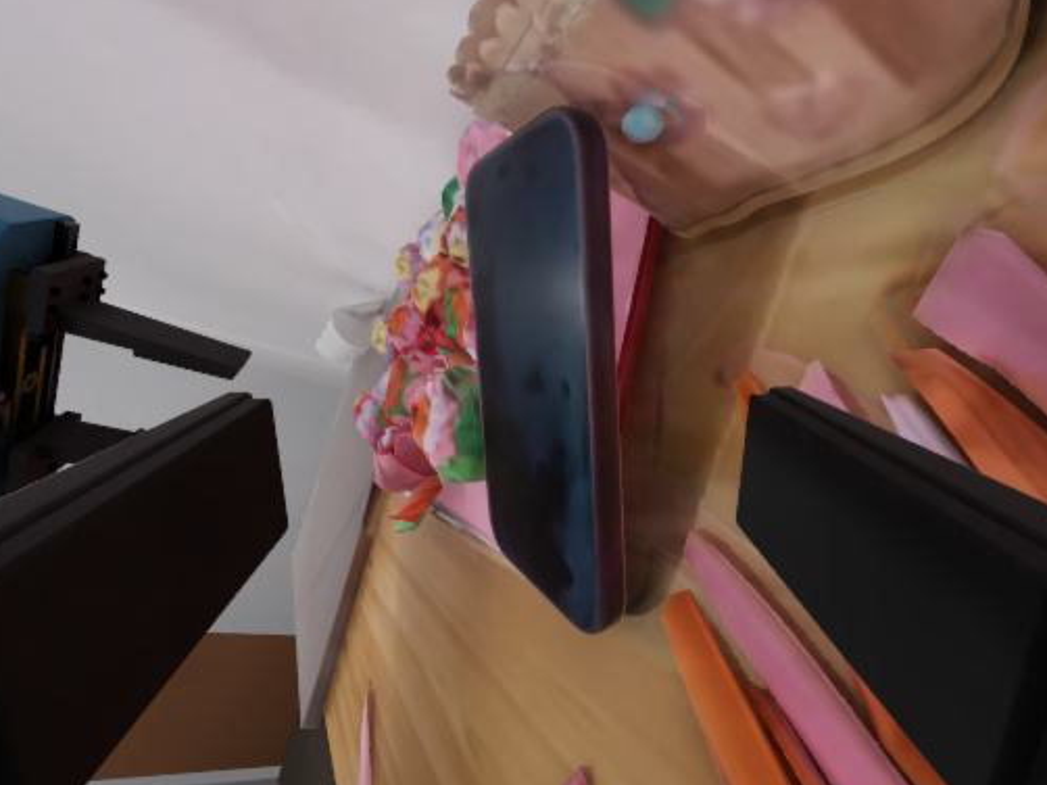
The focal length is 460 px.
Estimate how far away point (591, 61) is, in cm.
11.0
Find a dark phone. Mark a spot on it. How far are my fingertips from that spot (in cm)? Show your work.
Where the fingertips would meet: pixel (512, 468), depth ≈ 7.3 cm
Dark phone: pixel (514, 274), depth ≈ 14.9 cm
Forward = object depth − fingertip depth = 14.9 − 7.3 = 7.6 cm
Right of the fingertips ≈ -0.1 cm
Down from the fingertips ≈ -4.3 cm
Total distance = √(forward² + right² + down²) = √(7.6² + (-0.1)² + (-4.3)²) = 8.7 cm
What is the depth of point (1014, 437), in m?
0.08
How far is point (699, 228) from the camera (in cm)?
16.2
